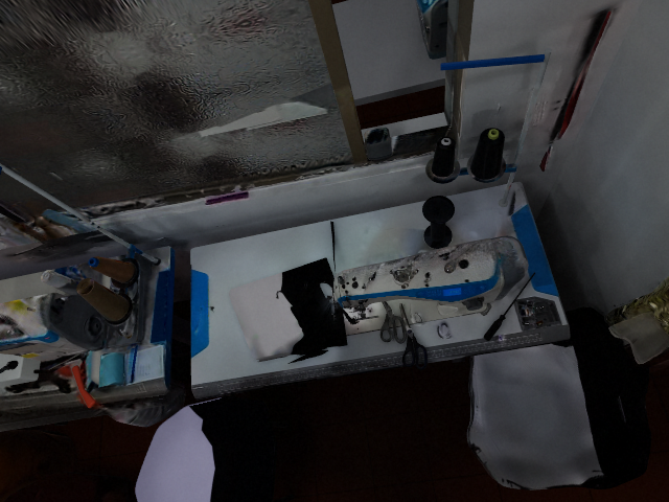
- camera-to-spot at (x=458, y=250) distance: 1.29 metres
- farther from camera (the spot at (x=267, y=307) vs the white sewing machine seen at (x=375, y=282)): the spot at (x=267, y=307)
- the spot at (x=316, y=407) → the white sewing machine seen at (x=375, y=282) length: 1.10 metres
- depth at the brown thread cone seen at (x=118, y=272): 1.46 metres
